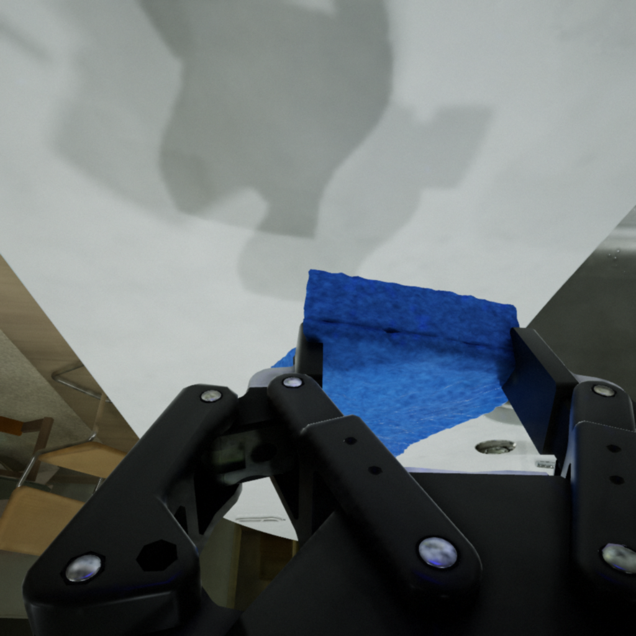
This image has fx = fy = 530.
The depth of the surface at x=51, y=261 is 321 millimetres.
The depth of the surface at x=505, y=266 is 313 millimetres.
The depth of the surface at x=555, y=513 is 88 millimetres.
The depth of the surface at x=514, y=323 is 165 millimetres.
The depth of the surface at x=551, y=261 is 307 millimetres.
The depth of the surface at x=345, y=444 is 94 millimetres.
